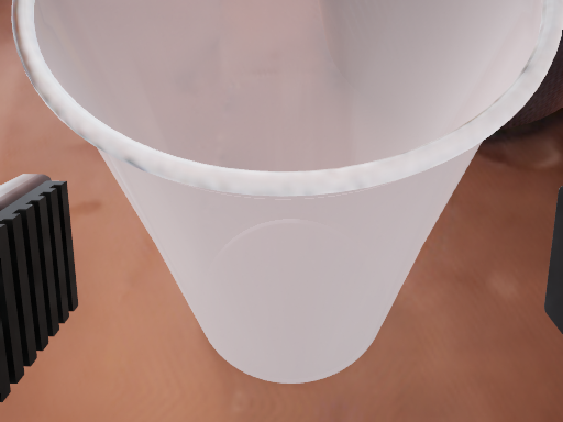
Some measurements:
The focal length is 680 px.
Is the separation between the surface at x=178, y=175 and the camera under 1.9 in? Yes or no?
No
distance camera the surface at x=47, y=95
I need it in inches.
Measured from the camera, the surface at x=47, y=95 is 3.3 in away.
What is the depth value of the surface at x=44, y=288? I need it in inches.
The depth of the surface at x=44, y=288 is 3.7 in.
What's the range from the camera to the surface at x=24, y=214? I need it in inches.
From where the picture was taken, the surface at x=24, y=214 is about 3.4 in away.
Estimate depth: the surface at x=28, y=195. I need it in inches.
From where the picture was taken, the surface at x=28, y=195 is about 3.7 in away.
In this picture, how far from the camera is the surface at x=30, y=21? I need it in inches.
The camera's distance to the surface at x=30, y=21 comes out to 3.6 in.
